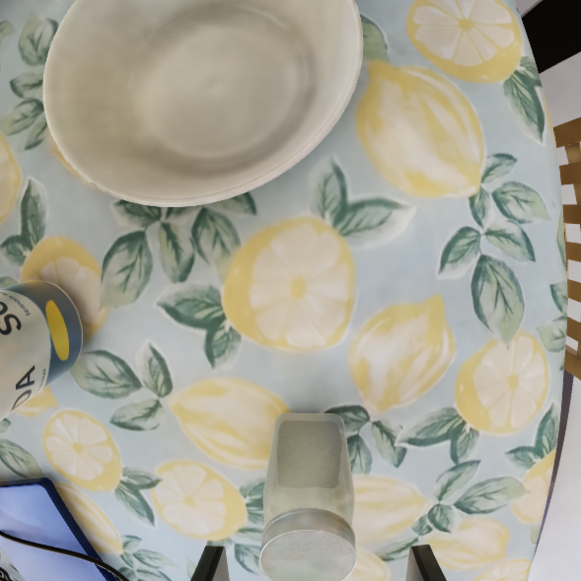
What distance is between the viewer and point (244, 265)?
0.218 m

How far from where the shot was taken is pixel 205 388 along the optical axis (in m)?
0.232

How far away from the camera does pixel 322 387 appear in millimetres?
228

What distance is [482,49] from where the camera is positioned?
0.187 meters

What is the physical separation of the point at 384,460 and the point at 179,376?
0.145m

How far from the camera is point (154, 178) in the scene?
182 mm

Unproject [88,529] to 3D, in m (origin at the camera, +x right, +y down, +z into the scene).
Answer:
(-0.183, 0.200, 0.263)

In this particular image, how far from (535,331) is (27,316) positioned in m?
0.296

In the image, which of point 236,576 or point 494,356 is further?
point 236,576

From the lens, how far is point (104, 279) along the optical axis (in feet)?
0.729

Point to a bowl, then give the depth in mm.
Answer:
[195, 74], 194 mm

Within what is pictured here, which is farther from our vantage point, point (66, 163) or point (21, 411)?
point (21, 411)

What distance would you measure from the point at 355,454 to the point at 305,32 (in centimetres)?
25.5

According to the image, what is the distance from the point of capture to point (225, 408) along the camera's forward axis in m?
0.234

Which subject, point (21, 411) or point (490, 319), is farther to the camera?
point (21, 411)

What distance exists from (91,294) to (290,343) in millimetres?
129

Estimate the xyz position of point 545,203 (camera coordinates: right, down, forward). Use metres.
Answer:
(0.155, -0.060, 0.202)

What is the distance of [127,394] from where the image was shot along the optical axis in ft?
0.773
